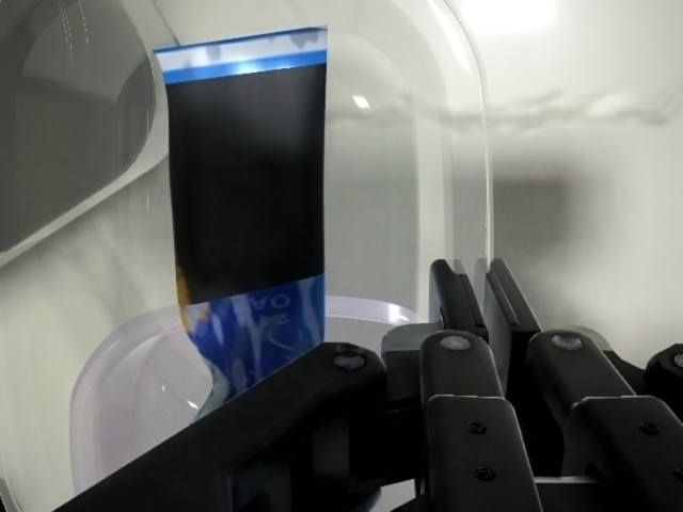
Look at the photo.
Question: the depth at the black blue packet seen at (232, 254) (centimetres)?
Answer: 21.4 centimetres

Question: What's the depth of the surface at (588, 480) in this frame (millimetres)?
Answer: 97 millimetres

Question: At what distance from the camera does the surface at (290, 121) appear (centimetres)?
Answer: 20.8 centimetres

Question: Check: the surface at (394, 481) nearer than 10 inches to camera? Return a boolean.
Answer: True

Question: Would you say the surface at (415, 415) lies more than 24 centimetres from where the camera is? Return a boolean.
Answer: False

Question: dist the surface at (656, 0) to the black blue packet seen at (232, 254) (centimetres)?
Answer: 17.8 centimetres

